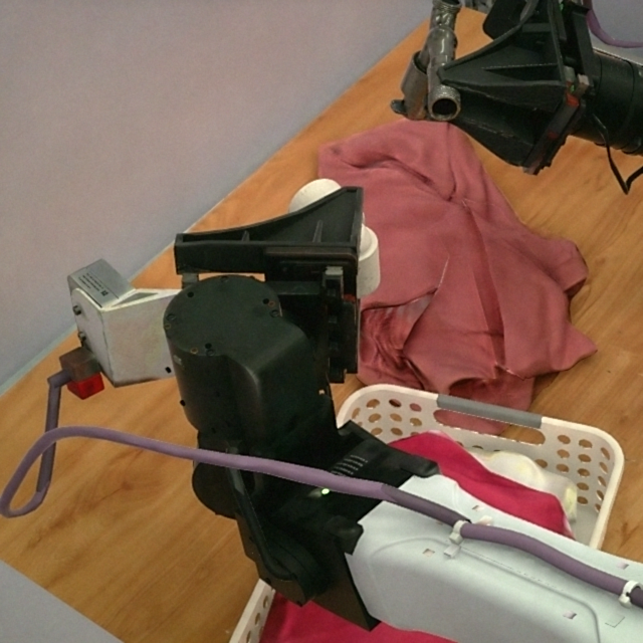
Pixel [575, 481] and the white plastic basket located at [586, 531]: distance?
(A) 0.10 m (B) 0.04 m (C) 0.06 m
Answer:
B
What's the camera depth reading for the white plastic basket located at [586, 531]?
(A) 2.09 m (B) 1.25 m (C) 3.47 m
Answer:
B
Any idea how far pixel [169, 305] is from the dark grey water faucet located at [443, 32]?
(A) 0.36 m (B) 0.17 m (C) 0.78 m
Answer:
A
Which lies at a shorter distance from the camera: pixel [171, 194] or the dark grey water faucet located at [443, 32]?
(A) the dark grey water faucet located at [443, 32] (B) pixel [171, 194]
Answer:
A
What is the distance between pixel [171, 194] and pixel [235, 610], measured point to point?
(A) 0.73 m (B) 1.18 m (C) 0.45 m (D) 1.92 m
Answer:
C
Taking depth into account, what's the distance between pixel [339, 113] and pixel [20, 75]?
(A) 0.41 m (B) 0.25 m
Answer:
A
